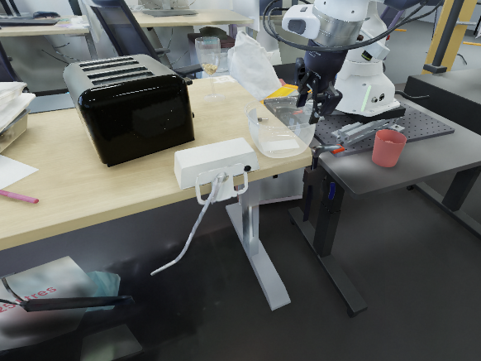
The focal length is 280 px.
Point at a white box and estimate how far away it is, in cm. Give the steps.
Position in the image: (227, 161)
Opposite edges: (177, 181), (258, 164)
Size in the image = √((258 - 177)² + (181 - 164)²) = 83 px
Physical size ≈ 18.8 cm
Depth = focal length · physical size / size in the image = 280 · 18.8 / 83 = 63.4 cm
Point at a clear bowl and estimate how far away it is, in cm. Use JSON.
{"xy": [269, 117], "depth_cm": 81.0}
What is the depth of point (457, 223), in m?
1.583
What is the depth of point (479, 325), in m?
1.127
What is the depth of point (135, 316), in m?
1.121
